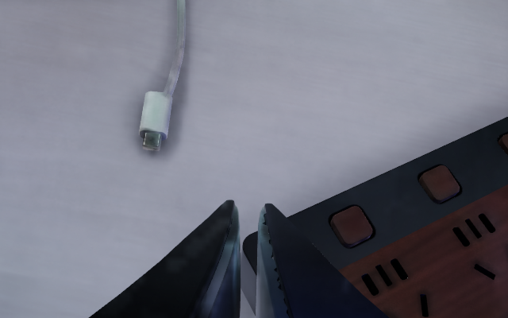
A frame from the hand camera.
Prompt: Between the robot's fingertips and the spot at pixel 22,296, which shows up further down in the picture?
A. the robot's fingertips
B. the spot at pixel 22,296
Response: B

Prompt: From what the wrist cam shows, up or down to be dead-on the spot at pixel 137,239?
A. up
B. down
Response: B

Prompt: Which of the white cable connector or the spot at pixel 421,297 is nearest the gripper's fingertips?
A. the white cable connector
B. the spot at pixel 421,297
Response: B

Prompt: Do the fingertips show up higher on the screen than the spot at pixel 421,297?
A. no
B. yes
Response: B

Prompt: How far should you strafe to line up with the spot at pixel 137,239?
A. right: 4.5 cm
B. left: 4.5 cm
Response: B

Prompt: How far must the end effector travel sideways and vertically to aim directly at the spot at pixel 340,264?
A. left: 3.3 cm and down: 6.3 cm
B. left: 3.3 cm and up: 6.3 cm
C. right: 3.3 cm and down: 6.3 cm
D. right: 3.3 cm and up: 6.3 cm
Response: C

